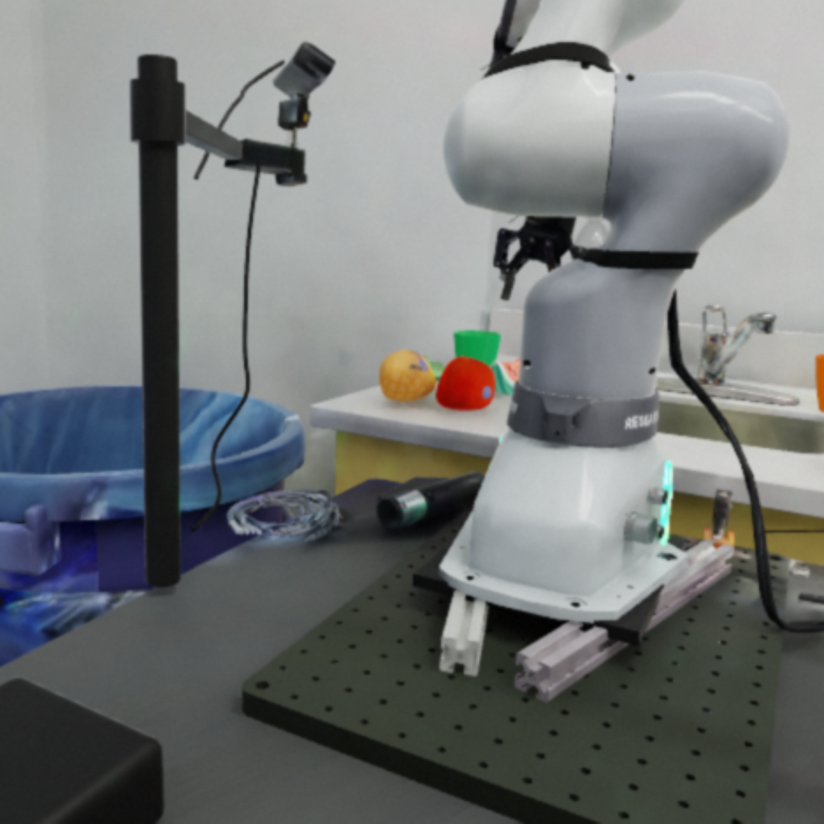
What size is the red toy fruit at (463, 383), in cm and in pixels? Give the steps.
Physical size ≈ 8.0 cm
Edge pixels: (437, 383), (495, 383)
Size in pixels = 495 − 437 = 58 px
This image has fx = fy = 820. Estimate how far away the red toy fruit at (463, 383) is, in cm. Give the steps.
Depth = focal length × physical size / size in pixels = 820 × 8.0 / 58 = 113.1 cm
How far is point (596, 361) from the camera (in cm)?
62.9
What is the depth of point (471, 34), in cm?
154.3
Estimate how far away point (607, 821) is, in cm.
41.7
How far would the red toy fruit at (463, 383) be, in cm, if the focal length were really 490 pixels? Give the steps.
Depth = focal length × physical size / size in pixels = 490 × 8.0 / 58 = 67.6 cm
